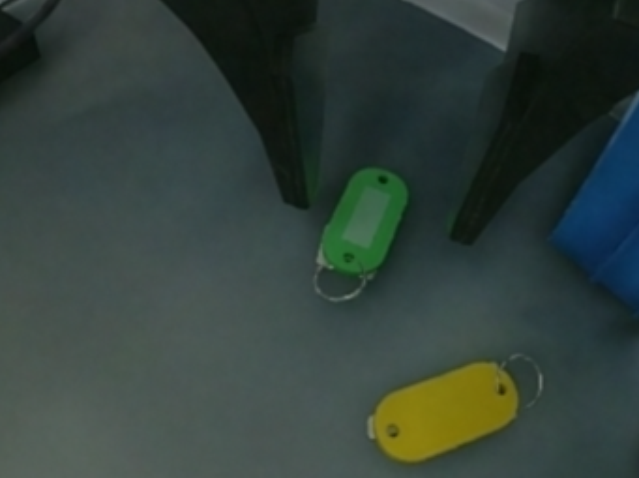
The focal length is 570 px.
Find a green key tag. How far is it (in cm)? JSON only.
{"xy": [362, 227], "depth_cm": 19.3}
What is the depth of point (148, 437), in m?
0.158
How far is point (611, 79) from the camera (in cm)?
8.9
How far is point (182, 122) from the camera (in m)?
0.227
